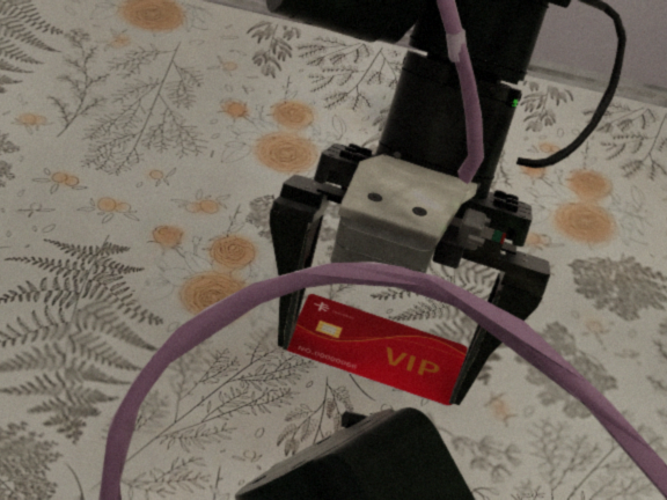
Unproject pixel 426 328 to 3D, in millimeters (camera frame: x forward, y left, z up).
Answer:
(935, -54, -45)

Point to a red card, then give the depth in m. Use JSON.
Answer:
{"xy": [408, 347], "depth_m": 0.810}

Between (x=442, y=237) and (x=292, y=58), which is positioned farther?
(x=292, y=58)

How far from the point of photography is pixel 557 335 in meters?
0.945

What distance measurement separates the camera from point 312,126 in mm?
1066

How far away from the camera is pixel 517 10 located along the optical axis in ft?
2.401

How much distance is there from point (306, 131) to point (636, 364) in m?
0.272

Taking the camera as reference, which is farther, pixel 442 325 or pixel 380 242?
pixel 442 325

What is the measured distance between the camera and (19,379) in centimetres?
86.2

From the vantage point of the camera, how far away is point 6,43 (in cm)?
109.0

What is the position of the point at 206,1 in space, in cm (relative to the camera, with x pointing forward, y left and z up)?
(116.2, 9.1, 17.8)

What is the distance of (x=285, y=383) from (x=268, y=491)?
1.322ft

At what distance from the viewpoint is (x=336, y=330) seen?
0.807m

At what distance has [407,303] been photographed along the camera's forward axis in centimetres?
94.8

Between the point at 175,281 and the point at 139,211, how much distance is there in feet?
0.214

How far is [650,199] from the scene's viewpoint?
1.057 m

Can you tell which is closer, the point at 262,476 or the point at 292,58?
the point at 262,476
